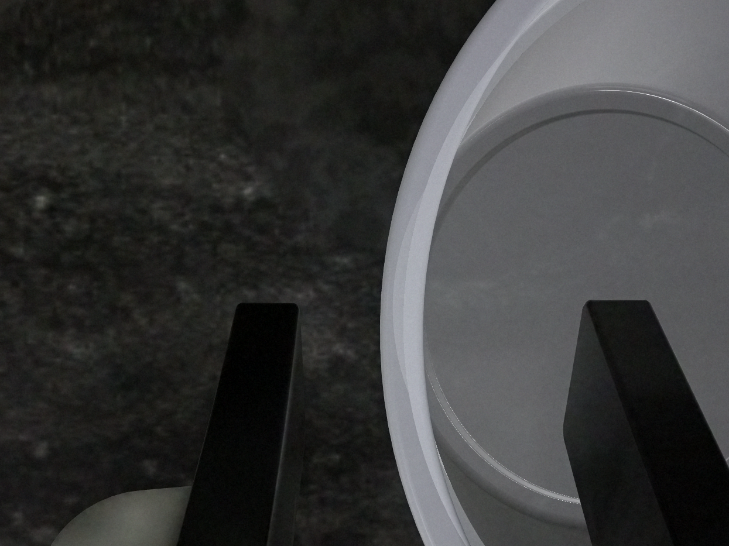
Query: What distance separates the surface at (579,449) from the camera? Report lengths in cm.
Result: 9.7 cm
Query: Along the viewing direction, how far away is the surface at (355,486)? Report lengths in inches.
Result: 6.6 in
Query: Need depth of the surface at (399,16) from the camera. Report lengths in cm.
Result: 16.9 cm
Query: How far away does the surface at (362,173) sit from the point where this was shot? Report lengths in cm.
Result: 16.8 cm
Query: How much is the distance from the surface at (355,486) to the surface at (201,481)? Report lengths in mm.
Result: 100 mm
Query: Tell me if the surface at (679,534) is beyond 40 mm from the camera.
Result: Yes
